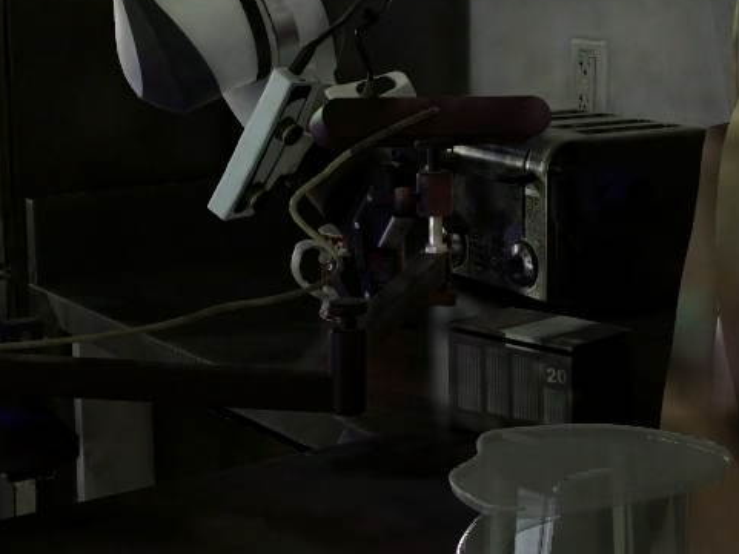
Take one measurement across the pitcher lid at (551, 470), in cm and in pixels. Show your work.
Real size ≈ 12.8 cm
Endpoints: (448, 478), (731, 458)
Size in the image = sqrt((731 - 448)^2 + (478 - 458)^2) = 284 px
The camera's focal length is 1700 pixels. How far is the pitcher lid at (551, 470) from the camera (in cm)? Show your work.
Depth = focal length * real size / size in the image = 1700 * 12.8 / 284 = 76.6 cm
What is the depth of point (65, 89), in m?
1.948
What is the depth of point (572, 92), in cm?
214.2
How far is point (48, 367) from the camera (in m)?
1.012
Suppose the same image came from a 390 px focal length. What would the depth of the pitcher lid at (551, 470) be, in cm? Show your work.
Depth = focal length * real size / size in the image = 390 * 12.8 / 284 = 17.6 cm
